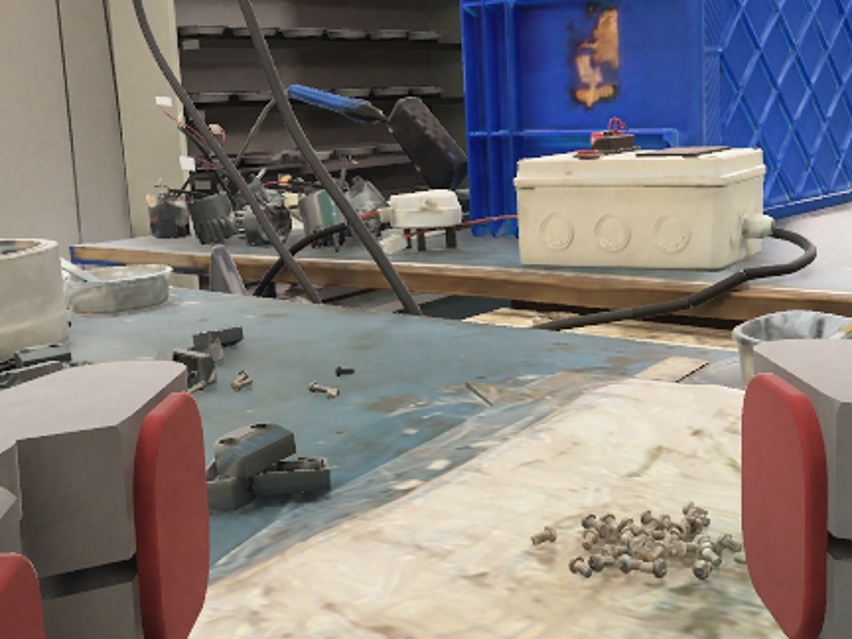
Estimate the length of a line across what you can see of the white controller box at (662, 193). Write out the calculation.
True span ≈ 18.4 cm
Edge pixels: (516, 188), (763, 198)
Span in the image = √((763 - 516)² + (198 - 188)²) = 247 px
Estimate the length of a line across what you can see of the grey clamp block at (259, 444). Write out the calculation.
True span ≈ 2.5 cm
Edge pixels: (217, 465), (288, 430)
Span in the image = √((288 - 217)² + (465 - 430)²) = 79 px
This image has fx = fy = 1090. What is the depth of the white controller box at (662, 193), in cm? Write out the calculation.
Depth = focal length · true span / span in the image = 1090 · 18.4 / 247 = 81.2 cm
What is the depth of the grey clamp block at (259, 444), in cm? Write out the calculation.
Depth = focal length · true span / span in the image = 1090 · 2.5 / 79 = 34.5 cm
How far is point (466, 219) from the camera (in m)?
1.109
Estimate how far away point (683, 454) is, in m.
0.339
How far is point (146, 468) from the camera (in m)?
0.127
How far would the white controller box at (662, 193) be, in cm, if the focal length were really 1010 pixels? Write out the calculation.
Depth = focal length · true span / span in the image = 1010 · 18.4 / 247 = 75.2 cm
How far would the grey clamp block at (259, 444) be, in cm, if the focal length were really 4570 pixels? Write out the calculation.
Depth = focal length · true span / span in the image = 4570 · 2.5 / 79 = 144.6 cm
